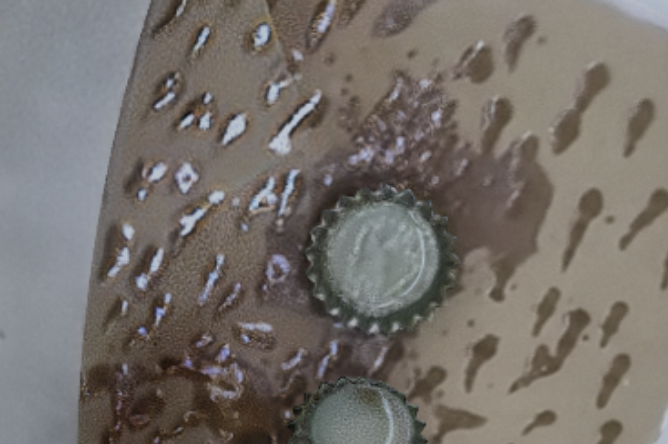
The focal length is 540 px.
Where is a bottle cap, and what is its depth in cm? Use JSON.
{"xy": [399, 253], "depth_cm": 11.2}
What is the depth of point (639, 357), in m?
0.120
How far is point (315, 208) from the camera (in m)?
0.115
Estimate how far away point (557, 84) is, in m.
0.111
